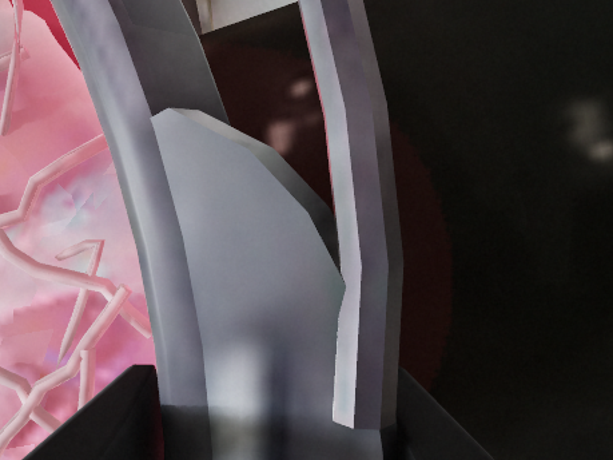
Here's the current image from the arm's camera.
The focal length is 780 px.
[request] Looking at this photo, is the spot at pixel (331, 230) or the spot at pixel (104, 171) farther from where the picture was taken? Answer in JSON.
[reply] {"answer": "spot at pixel (104, 171)"}
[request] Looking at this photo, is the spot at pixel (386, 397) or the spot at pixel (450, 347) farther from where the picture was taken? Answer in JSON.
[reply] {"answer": "spot at pixel (450, 347)"}
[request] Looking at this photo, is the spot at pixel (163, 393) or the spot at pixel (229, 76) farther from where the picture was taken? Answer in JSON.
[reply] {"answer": "spot at pixel (229, 76)"}
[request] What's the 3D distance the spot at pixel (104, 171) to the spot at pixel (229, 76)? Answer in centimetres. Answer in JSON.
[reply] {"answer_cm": 9.5}
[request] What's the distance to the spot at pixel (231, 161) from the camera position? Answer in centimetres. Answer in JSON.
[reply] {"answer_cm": 7.1}
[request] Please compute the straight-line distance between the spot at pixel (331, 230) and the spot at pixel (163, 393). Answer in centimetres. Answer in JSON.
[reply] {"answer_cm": 2.3}
